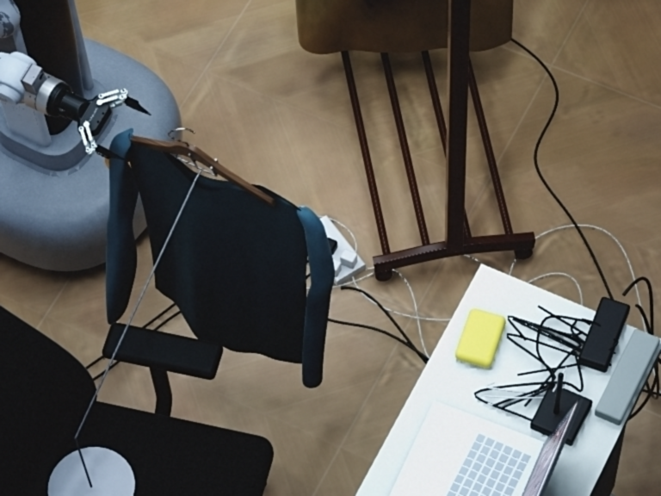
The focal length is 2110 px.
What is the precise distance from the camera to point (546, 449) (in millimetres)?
3950

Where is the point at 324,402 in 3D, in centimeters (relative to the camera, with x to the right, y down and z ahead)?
(-1.3, 36.3, 496.4)

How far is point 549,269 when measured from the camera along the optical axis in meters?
5.123

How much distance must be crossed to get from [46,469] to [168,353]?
35.3 cm

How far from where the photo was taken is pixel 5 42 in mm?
4621

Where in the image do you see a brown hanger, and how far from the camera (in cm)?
(176,145), 399.8 cm

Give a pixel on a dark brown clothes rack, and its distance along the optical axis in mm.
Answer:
(460,230), 4963 mm

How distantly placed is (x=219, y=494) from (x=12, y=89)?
3.039 ft

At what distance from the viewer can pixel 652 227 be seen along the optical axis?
5.171 meters

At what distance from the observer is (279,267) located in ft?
13.950

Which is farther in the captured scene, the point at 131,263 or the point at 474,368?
the point at 131,263

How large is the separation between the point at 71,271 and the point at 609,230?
52.10 inches

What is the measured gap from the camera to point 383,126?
535.2 cm

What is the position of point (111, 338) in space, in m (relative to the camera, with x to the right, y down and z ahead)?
(-0.446, 0.185, 4.301)

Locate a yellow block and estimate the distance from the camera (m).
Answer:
(487,340), 4.141 m

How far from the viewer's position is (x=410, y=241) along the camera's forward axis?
5.178m

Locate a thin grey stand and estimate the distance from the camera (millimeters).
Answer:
(97, 468), 4365 millimeters

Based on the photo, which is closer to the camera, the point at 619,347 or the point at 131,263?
the point at 619,347

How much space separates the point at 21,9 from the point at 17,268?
86.6 centimetres

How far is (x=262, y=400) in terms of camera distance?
497.3cm

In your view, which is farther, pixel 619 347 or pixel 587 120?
pixel 587 120
